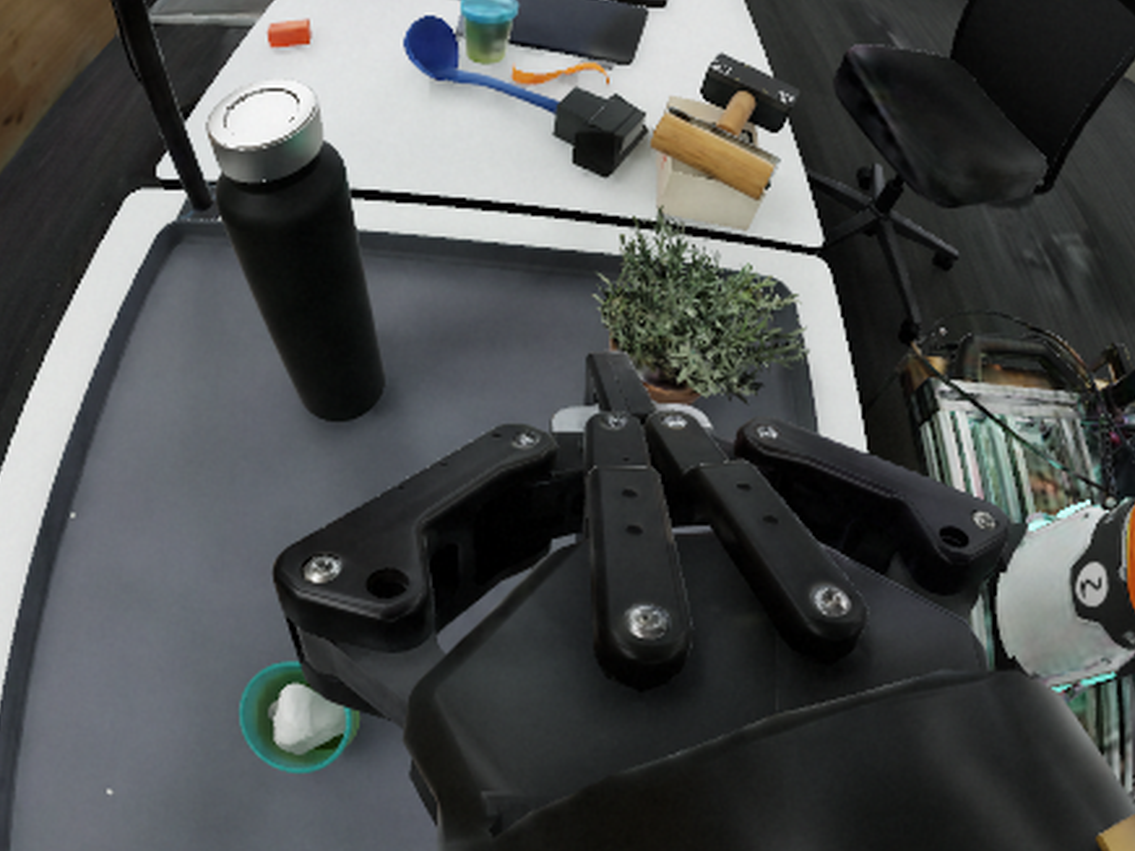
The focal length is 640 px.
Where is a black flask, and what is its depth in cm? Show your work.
Location: (326, 342)
Endpoints: (257, 305), (364, 272)
Size in the image = sqrt((364 - 257)^2 + (305 - 272)^2) = 112 px
Real size ≈ 6.7 cm
Depth = focal length * real size / size in the image = 640 * 6.7 / 112 = 38.3 cm
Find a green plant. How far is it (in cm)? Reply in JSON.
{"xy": [667, 360], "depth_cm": 40.9}
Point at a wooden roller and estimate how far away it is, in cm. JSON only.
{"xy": [751, 178], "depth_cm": 55.6}
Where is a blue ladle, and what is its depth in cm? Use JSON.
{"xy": [615, 131], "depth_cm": 63.5}
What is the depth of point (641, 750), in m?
0.060
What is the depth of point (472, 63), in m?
0.765
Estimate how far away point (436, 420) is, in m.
0.489
